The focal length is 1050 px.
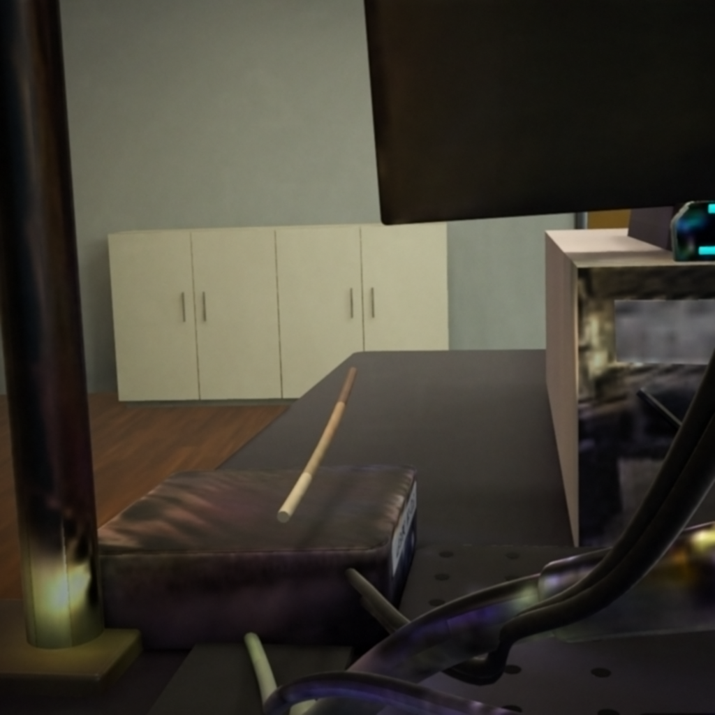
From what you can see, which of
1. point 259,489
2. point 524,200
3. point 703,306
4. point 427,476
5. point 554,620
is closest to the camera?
point 554,620

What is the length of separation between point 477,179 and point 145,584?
0.25m

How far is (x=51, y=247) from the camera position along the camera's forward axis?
0.33 m

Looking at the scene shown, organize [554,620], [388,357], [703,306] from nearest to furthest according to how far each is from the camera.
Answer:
[554,620], [703,306], [388,357]

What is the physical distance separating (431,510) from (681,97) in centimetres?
22.6

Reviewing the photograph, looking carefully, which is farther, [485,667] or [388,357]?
[388,357]

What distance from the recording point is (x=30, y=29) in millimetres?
320

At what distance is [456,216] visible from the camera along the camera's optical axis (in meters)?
0.51

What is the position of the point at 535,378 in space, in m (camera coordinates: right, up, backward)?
(0.154, -0.018, -0.910)

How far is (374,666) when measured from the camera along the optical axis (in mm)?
224

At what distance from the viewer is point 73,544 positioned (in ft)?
1.13

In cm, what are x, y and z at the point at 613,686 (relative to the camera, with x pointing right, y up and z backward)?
(7.1, -9.2, -29.4)

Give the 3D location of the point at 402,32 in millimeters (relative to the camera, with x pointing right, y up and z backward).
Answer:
(20, 147, -477)

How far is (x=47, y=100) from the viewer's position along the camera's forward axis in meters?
0.33

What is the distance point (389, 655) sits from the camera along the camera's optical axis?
220 millimetres

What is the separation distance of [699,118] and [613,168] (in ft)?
0.14

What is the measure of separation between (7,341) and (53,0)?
107mm

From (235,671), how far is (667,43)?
322mm

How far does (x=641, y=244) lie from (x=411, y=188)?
139 mm

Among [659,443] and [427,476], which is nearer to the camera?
[659,443]

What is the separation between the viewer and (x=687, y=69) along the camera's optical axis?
467mm

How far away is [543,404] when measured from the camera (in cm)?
79.0

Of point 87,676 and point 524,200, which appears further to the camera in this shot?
point 524,200
